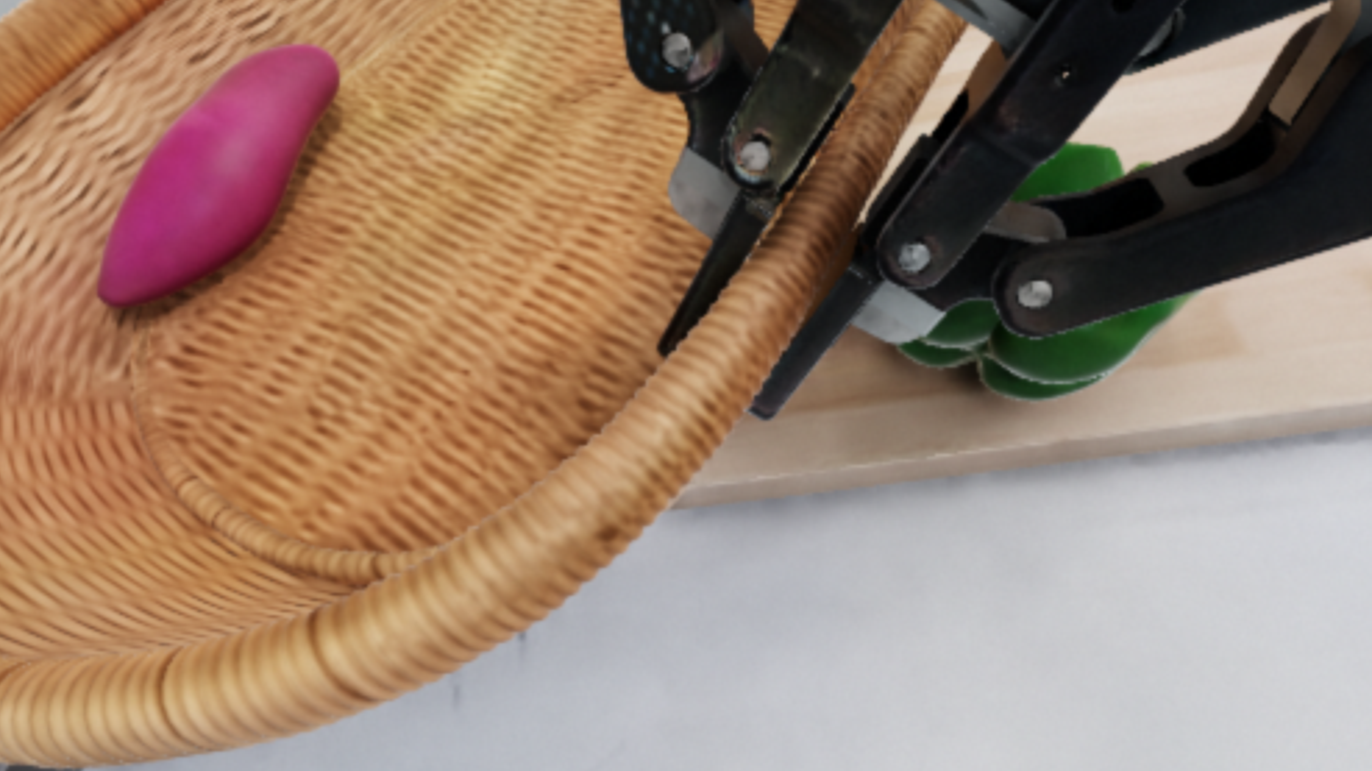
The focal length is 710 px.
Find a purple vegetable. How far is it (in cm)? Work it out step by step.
Pixel: (249, 121)
Edges: (149, 303), (282, 44)
Span in pixels = sqrt((282 - 149)**2 + (303 - 44)**2) = 291 px
Real span ~ 9.9 cm
Depth = focal length * real span / span in pixels = 710 * 9.9 / 291 = 24.2 cm
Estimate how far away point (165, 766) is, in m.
0.226
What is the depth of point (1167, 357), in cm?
21.0
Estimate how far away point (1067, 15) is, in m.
0.084
